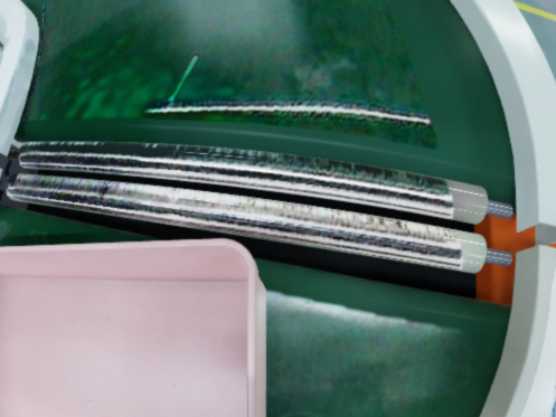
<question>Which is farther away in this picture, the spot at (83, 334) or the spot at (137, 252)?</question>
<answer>It's the spot at (83, 334).</answer>
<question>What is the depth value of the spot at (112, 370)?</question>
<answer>The camera is 226 mm from the spot at (112, 370).</answer>
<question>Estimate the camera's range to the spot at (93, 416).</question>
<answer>I'd estimate 216 mm.</answer>
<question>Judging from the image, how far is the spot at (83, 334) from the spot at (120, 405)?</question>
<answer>Estimated: 65 mm.</answer>
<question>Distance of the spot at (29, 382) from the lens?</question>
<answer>Around 229 mm.</answer>
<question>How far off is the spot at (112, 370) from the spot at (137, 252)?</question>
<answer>The distance is about 138 mm.</answer>
